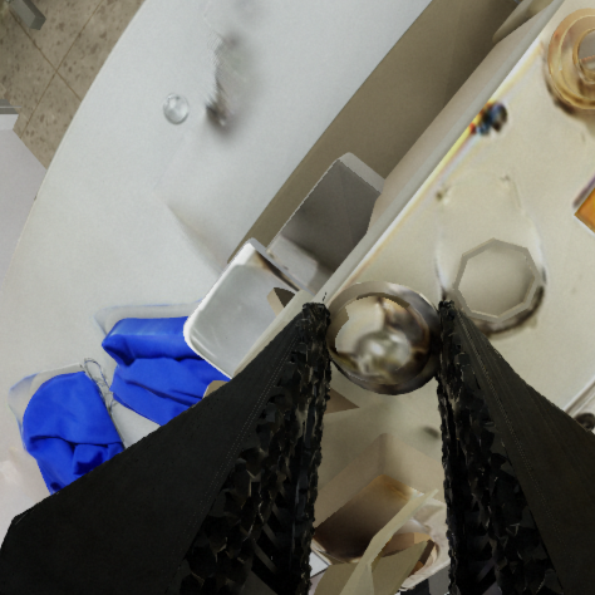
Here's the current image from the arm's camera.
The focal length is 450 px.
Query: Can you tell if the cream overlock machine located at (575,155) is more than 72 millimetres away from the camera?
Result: yes
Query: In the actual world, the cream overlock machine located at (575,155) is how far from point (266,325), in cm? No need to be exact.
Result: 21
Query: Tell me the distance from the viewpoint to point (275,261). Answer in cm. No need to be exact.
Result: 27
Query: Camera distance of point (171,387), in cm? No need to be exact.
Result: 37
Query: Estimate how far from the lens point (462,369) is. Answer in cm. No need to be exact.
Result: 7
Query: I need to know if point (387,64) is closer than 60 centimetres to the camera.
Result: yes
